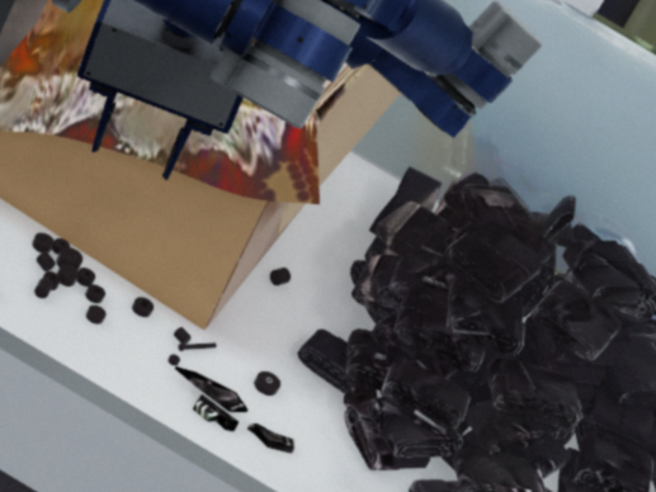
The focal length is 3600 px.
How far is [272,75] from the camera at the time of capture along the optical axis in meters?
3.062

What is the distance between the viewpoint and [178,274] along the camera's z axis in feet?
12.346

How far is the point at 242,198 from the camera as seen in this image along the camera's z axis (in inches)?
145.19

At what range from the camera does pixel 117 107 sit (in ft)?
12.031

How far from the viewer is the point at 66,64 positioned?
3680 millimetres

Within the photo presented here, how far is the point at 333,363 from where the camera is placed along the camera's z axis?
378.9 cm

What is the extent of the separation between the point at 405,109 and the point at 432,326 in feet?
1.290

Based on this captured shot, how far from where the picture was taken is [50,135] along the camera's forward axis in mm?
3747

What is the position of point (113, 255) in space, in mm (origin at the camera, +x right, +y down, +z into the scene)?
(-225, 10, 3784)

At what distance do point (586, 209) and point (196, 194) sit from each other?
1.789 feet

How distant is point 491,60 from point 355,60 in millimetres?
127

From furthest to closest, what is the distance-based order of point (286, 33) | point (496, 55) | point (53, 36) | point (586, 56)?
point (586, 56), point (53, 36), point (496, 55), point (286, 33)

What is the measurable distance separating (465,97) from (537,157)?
69.5cm

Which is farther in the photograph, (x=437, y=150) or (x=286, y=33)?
(x=437, y=150)

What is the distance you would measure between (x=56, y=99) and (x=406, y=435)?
0.499 m

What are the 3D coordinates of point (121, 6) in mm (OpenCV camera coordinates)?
(-193, -223, 3356)

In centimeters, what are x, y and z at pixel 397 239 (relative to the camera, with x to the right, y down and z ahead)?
(7.5, -0.7, 385.2)

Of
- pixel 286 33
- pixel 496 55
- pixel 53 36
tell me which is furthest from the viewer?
pixel 53 36

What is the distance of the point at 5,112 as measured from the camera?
12.262ft

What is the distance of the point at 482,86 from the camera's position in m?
3.347

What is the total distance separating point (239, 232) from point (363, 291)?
0.212 meters

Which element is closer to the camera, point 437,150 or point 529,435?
point 529,435

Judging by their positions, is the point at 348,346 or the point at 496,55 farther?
the point at 348,346
